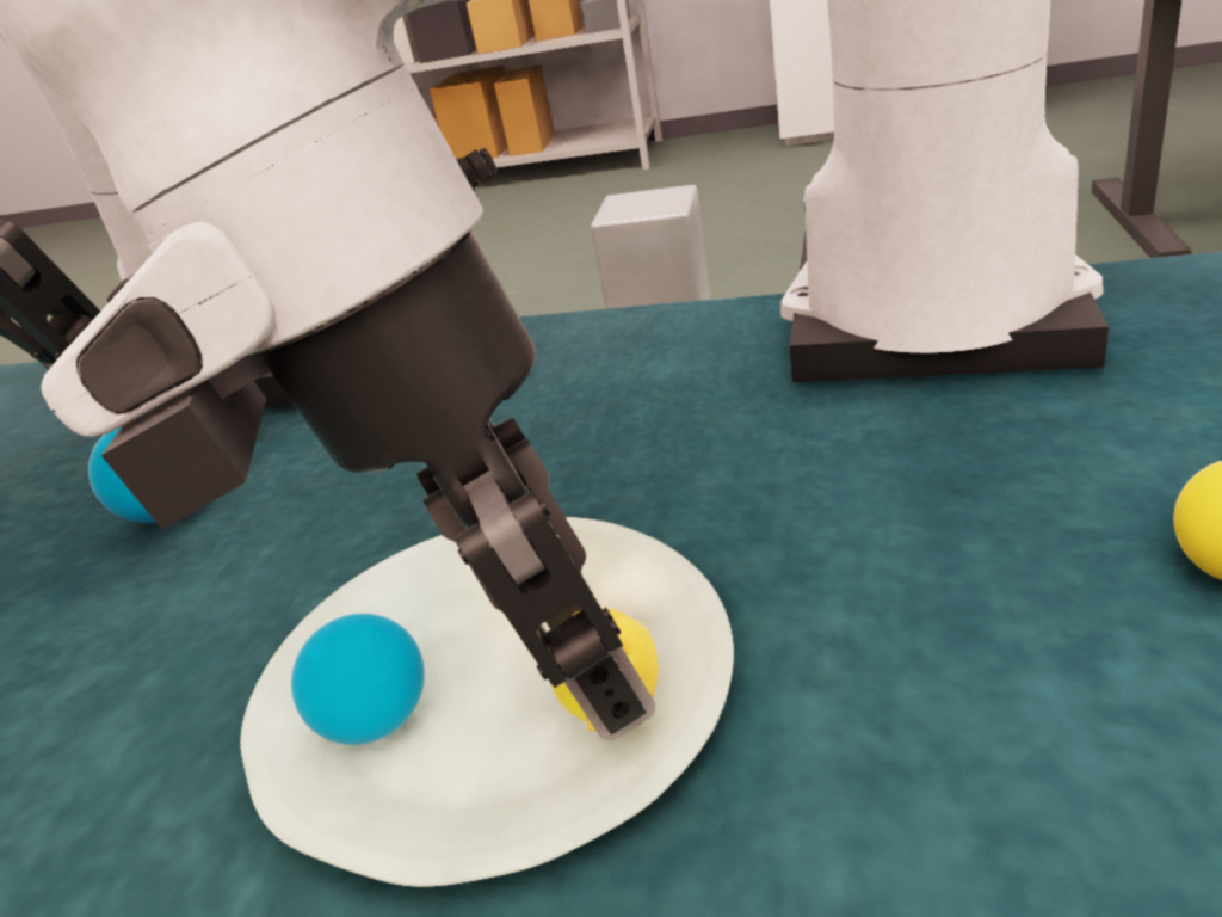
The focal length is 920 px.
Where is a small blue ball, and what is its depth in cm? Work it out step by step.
Location: (331, 674)
Edge pixels: (291, 678), (424, 678)
Size in the image = 424 - 291 = 133 px
Physical size: about 4.9 cm
Depth = focal length * physical size / size in the image = 920 * 4.9 / 133 = 33.9 cm
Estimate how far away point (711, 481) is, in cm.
48.7
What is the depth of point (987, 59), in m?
0.452
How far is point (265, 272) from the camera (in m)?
0.239
